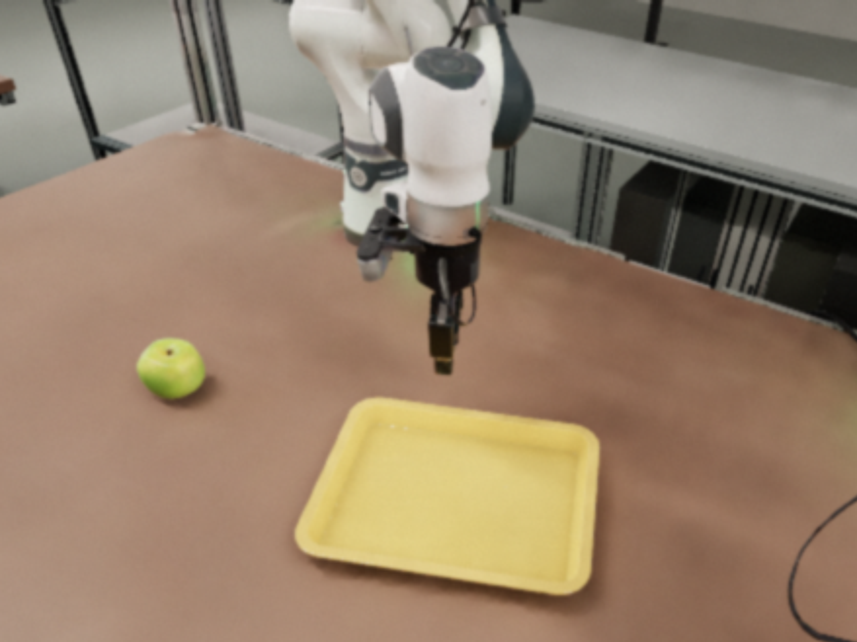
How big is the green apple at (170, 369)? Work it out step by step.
Actual span ~ 8.2 cm
Edges: (170, 339), (170, 397)
Span in the image = 397 - 339 = 58 px
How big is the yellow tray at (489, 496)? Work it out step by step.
Actual span ~ 33.5 cm
Edges: (322, 471), (595, 514)
Span in the image = sqrt((595 - 322)**2 + (514 - 471)**2) = 276 px
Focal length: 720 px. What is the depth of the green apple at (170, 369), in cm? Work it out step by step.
Depth = focal length * actual span / span in the image = 720 * 8.2 / 58 = 101.8 cm
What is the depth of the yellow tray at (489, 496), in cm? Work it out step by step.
Depth = focal length * actual span / span in the image = 720 * 33.5 / 276 = 87.4 cm
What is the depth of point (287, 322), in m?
1.164
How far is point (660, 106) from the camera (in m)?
2.022
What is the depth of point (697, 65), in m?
2.330
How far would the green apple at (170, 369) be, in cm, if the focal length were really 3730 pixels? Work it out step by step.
Depth = focal length * actual span / span in the image = 3730 * 8.2 / 58 = 527.3 cm
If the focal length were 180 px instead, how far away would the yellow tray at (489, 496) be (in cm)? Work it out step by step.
Depth = focal length * actual span / span in the image = 180 * 33.5 / 276 = 21.8 cm
